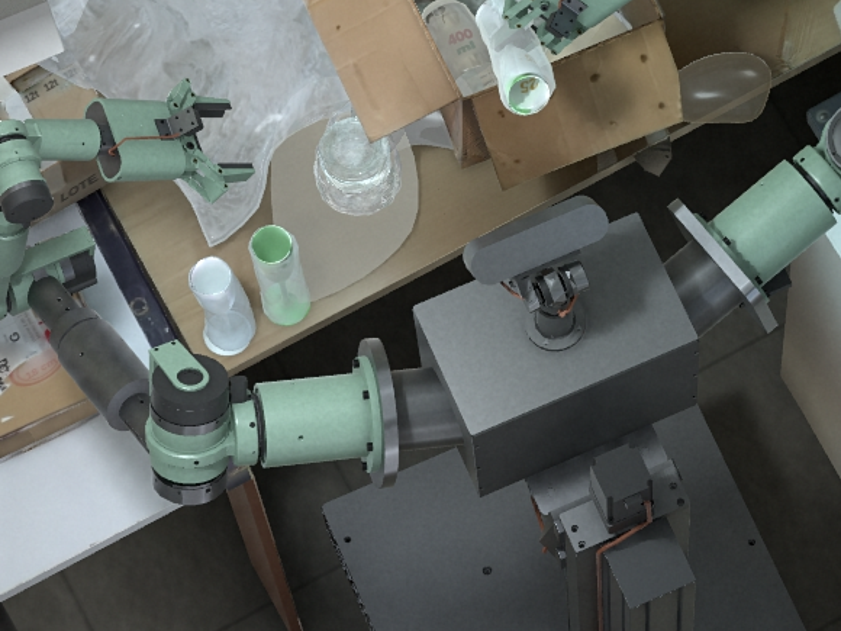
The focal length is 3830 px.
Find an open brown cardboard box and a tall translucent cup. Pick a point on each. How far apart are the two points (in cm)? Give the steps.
Open brown cardboard box: at (595, 110), depth ≈ 470.1 cm
Tall translucent cup: at (515, 48), depth ≈ 447.0 cm
Gap across the image ≈ 12.0 cm
Depth gap = 470.1 − 447.0 = 23.1 cm
Total distance = √(gap across the image² + depth gap²) = √(12.0² + 23.1²) = 26.0 cm
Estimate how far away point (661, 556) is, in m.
4.25
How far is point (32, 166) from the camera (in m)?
4.19
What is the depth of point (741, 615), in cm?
515.3
